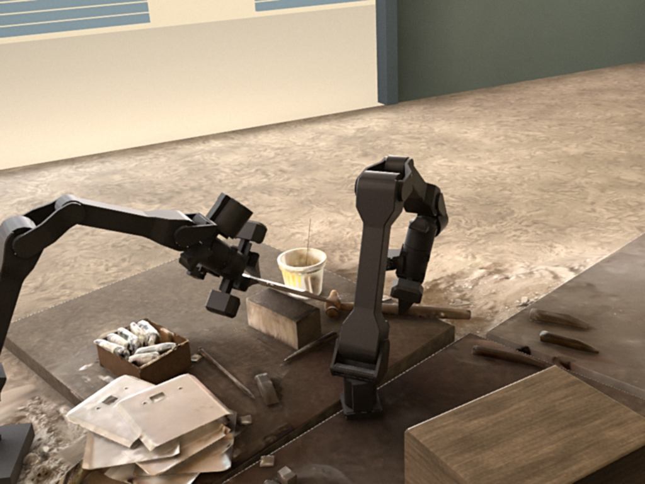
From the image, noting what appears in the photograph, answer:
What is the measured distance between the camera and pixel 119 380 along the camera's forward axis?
1.31 m

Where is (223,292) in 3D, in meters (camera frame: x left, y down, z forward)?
(0.183, 0.094, 1.358)

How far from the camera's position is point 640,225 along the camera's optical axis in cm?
201.9

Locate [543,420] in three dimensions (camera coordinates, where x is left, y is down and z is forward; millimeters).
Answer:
(-297, 241, 988)

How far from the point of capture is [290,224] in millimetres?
2164

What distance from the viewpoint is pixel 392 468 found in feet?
3.68

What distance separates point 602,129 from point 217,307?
2.13m

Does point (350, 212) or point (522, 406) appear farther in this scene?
point (350, 212)

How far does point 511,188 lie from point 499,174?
0.14 metres

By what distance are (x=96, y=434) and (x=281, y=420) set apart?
302mm

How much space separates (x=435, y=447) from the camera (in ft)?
3.12

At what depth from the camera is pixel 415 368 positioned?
136.8 centimetres

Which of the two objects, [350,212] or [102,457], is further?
[350,212]

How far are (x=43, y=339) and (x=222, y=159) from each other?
4.548 ft

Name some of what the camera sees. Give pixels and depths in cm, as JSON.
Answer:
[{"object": "cover plate", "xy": [101, 418], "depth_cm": 121.3}, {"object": "rectangular block", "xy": [272, 304], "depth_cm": 149.3}, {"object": "wooden handled hammer", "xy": [434, 311], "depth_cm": 152.6}]

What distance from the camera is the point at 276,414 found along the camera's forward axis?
1262 mm

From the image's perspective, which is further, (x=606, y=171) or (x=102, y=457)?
(x=606, y=171)

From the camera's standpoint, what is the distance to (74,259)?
2007mm
